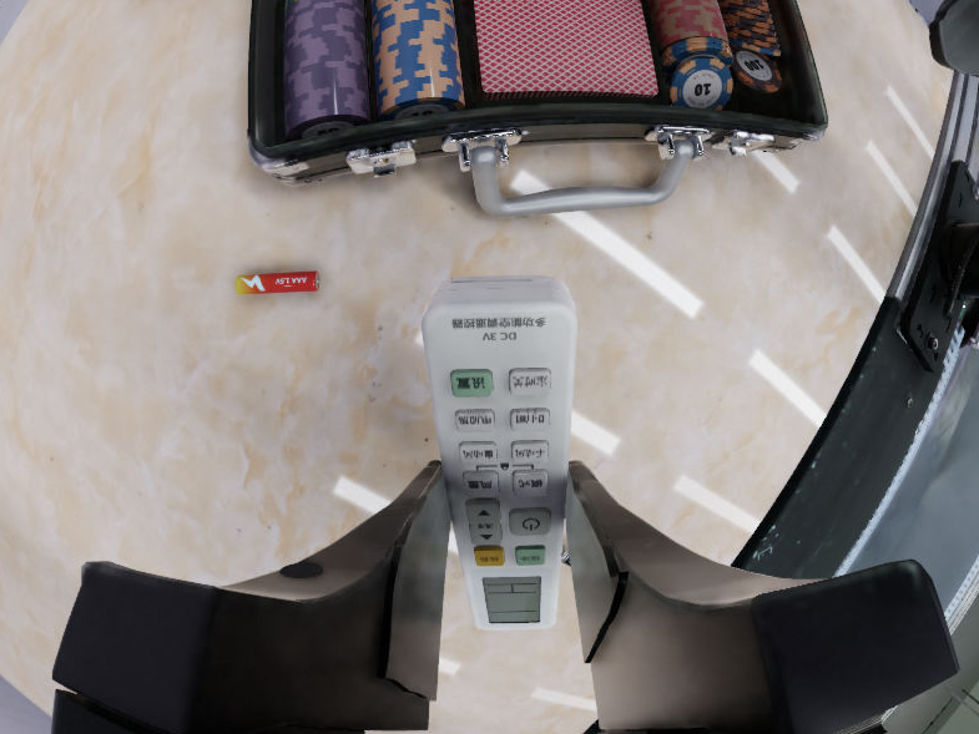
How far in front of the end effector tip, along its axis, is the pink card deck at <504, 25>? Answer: Around 17.0 centimetres
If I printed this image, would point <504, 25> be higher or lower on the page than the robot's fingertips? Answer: Higher
